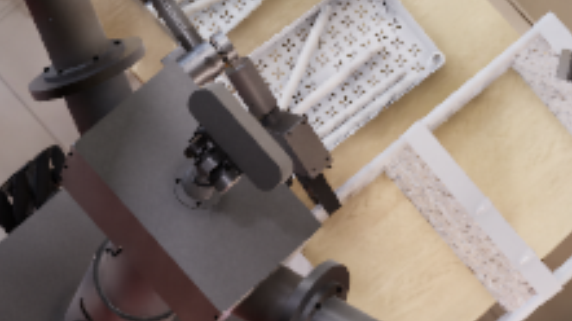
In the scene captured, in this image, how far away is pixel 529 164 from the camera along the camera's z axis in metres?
3.88

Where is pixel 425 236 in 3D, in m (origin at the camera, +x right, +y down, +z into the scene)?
(0.220, 0.120, 3.827)

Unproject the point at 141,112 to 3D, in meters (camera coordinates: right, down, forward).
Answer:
(-0.188, -0.062, 3.134)

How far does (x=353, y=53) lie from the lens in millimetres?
3877

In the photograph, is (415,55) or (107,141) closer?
(107,141)

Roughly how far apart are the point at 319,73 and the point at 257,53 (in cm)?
10.6

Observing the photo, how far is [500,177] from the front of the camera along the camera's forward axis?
12.702 ft

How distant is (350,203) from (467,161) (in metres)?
0.20

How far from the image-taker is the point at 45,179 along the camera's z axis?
4389mm

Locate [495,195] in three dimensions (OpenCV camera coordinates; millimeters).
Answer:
(333, 55, 3863)

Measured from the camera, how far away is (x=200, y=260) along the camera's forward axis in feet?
10.18

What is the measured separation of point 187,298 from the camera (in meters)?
3.18

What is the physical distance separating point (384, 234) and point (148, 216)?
2.582 feet

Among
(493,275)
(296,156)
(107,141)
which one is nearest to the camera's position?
(107,141)

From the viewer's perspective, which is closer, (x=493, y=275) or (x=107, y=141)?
(x=107, y=141)

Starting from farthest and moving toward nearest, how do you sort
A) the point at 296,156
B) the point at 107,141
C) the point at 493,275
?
the point at 493,275, the point at 296,156, the point at 107,141

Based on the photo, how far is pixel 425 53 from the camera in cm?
389.3

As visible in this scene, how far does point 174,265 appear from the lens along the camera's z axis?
311.2cm

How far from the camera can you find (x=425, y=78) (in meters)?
3.89

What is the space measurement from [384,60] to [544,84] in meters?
0.26

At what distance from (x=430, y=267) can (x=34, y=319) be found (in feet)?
2.59

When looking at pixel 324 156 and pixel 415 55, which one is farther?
pixel 415 55

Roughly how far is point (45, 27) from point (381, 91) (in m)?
0.82
